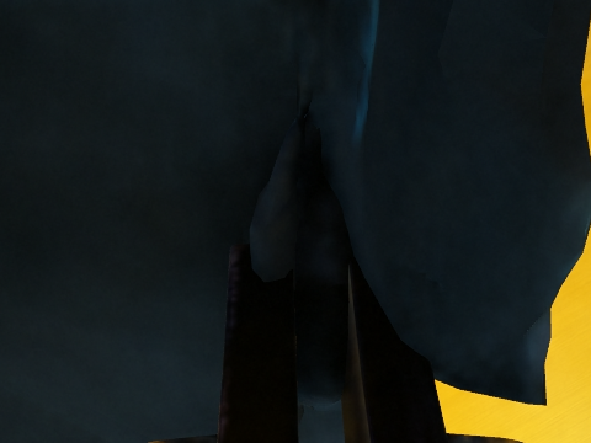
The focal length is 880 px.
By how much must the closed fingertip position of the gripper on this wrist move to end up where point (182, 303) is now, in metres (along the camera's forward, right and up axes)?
(0.014, -0.018, -0.001)

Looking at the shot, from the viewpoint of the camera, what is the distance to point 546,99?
2.61 inches

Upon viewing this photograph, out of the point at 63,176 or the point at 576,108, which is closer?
the point at 576,108

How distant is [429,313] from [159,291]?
5.1cm

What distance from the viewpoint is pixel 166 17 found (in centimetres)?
9.6

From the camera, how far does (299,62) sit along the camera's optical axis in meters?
0.095

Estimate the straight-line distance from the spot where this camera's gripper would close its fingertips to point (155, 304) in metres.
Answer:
0.027

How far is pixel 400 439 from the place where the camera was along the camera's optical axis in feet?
0.261

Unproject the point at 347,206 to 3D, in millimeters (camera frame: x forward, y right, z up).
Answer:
(96, 6, 2)

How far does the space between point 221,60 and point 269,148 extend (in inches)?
0.47

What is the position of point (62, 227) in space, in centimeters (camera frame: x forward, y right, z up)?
(12.0, -3.2, -0.1)

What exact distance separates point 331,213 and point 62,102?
0.036 metres

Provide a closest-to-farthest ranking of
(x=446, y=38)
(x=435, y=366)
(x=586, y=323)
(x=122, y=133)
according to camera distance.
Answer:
(x=446, y=38), (x=435, y=366), (x=122, y=133), (x=586, y=323)

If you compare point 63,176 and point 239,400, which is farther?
point 63,176

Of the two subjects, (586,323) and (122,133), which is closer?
(122,133)

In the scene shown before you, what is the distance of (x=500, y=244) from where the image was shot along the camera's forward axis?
0.071 m

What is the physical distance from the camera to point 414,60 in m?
0.069

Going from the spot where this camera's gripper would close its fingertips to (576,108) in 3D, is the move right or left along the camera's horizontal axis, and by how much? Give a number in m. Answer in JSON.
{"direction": "right", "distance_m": 0.019}

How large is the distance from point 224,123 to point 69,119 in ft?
0.067

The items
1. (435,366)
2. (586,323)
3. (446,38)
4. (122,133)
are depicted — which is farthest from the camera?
(586,323)

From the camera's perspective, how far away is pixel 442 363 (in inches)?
3.36

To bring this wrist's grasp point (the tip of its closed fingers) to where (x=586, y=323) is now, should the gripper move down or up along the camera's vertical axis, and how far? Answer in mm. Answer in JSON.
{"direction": "down", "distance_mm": 29}

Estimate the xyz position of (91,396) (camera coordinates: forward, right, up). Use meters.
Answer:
(0.139, -0.032, -0.028)

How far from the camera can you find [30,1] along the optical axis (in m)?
0.099

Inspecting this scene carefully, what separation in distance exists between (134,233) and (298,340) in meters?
0.029

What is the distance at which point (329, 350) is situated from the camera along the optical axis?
0.101 meters
